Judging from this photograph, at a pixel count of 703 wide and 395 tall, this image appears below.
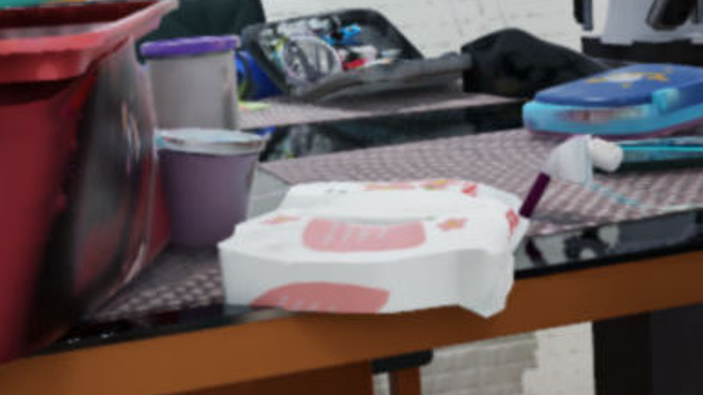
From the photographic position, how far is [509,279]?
45.4 cm

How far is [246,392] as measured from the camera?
2.766 feet

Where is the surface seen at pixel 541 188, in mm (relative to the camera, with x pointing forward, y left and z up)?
(568, -99, 5)

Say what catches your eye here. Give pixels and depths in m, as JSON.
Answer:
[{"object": "blue case", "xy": [625, 108], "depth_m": 0.769}]

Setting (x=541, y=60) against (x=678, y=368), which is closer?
(x=541, y=60)

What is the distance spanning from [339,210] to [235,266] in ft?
0.227

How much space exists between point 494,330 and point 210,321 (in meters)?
0.135

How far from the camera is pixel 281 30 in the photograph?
120.1 cm

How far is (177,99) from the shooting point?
698 millimetres

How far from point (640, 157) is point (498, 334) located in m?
0.231

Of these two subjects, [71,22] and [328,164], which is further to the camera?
[328,164]

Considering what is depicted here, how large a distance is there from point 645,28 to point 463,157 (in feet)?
2.098

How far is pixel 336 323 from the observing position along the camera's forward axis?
1.579 ft

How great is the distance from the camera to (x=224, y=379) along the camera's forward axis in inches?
18.48

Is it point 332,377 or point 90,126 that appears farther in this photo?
point 332,377

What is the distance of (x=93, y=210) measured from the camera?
44.5cm

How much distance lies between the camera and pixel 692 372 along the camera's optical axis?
140.7cm

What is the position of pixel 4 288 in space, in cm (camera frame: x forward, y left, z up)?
(39.6, 13.0, -3.4)
